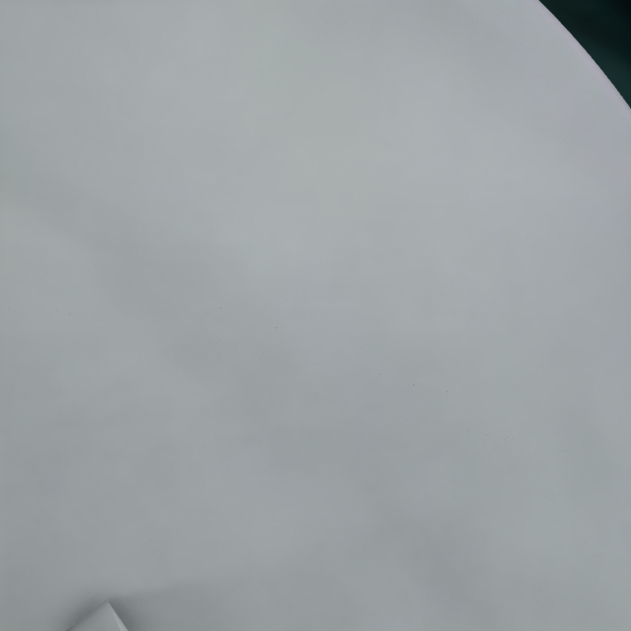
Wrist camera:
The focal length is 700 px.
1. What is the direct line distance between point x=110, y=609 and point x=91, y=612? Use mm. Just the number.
12
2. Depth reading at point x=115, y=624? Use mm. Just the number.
180
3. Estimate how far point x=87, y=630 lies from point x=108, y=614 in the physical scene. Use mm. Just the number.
7
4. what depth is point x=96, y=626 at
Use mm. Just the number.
187
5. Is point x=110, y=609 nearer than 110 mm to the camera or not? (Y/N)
N
